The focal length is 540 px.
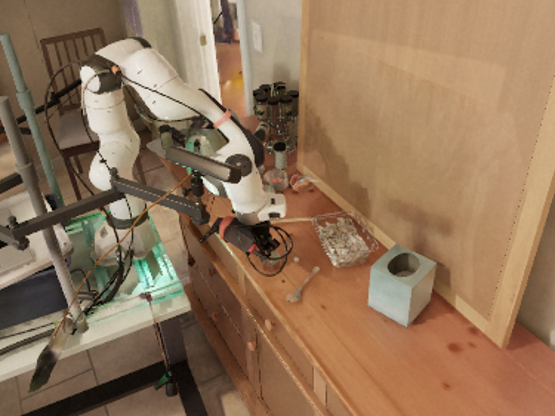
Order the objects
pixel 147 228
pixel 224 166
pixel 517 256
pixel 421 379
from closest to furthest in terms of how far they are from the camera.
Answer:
pixel 224 166, pixel 517 256, pixel 421 379, pixel 147 228

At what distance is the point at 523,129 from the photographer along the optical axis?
3.538ft

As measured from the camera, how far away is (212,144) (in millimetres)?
1831

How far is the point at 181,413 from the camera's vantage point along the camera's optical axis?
2191 millimetres

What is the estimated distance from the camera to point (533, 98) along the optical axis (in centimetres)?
103.8

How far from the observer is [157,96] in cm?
128.8

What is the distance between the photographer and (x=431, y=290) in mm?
1421

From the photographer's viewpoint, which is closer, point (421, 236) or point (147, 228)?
point (421, 236)

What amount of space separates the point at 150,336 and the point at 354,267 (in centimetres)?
130.4

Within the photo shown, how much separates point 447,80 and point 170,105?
63.8 centimetres

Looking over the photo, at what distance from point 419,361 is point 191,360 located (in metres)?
1.323

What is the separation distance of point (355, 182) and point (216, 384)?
1.134 meters

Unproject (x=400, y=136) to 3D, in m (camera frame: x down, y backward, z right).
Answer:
(-0.183, -1.404, 0.309)

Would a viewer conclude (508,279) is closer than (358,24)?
Yes

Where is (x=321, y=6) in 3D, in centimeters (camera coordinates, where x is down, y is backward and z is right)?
(-58.3, -154.4, 12.7)

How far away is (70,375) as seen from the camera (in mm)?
2348

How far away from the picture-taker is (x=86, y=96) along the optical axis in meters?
1.428
